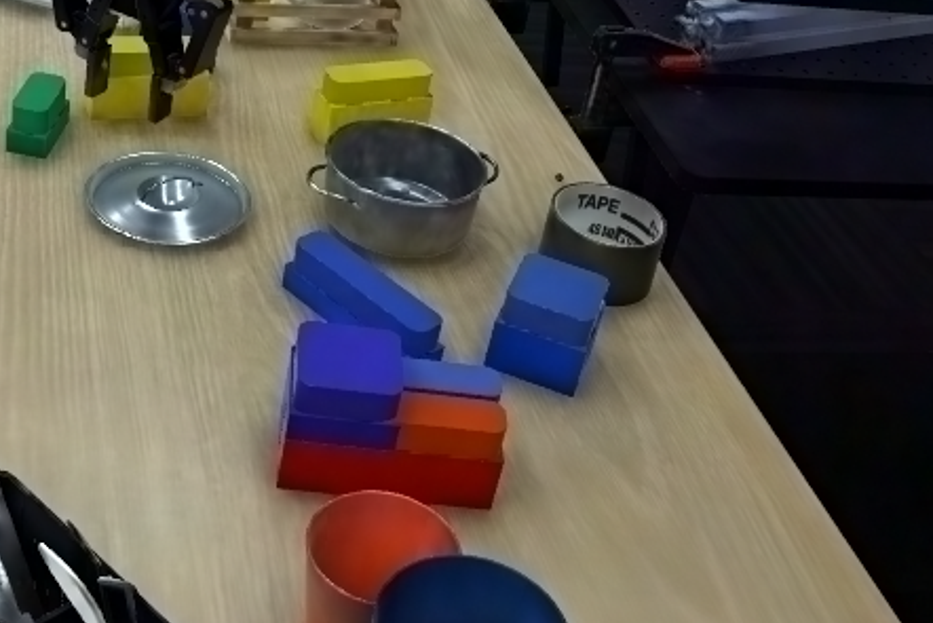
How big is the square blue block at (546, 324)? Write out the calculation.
Physical size ~ 8.4 cm
Edges: (526, 381), (568, 264)
Size in the image = sqrt((568 - 526)**2 + (381 - 264)**2) = 124 px
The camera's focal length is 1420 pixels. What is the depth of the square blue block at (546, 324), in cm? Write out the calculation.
Distance from the camera = focal length * physical size / size in the image = 1420 * 8.4 / 124 = 96.2 cm
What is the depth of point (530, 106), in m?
1.264
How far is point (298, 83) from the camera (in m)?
1.230
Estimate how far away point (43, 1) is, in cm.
125.8
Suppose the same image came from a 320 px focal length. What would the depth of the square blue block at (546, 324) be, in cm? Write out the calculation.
Distance from the camera = focal length * physical size / size in the image = 320 * 8.4 / 124 = 21.7 cm
